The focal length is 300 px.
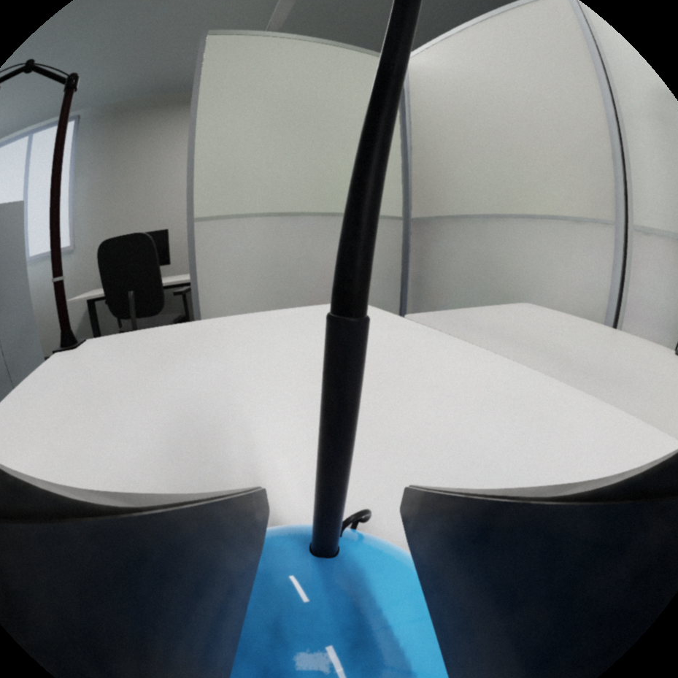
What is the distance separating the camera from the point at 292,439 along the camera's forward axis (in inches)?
9.54

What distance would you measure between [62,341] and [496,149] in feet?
4.854

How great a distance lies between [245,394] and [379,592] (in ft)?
0.872

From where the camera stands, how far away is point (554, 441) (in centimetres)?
21.4

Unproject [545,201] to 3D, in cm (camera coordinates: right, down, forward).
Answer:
(70.0, -46.6, 75.3)

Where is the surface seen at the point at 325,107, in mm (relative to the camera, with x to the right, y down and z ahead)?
(-50, -1045, 1049)

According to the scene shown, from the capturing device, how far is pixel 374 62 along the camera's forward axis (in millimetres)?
1042

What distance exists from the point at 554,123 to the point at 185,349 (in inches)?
48.98

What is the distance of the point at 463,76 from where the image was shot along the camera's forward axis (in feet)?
2.734

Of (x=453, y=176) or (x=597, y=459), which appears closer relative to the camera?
(x=597, y=459)

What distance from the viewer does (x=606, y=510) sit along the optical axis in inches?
0.64

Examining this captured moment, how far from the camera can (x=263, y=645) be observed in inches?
2.28

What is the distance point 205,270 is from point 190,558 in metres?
1.203

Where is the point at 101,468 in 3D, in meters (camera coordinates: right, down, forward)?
(-0.201, 0.110, 0.175)

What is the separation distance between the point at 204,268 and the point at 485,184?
116.1 cm

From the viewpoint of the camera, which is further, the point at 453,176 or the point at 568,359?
the point at 453,176

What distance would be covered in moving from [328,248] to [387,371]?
99.3cm

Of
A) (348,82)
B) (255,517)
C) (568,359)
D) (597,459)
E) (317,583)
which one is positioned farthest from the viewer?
(348,82)

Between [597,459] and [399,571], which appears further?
[597,459]

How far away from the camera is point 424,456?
0.716 ft

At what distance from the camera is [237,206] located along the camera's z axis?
41.43 inches

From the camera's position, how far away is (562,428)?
0.760 ft

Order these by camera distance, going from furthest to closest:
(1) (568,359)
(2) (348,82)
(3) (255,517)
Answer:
(2) (348,82) → (1) (568,359) → (3) (255,517)
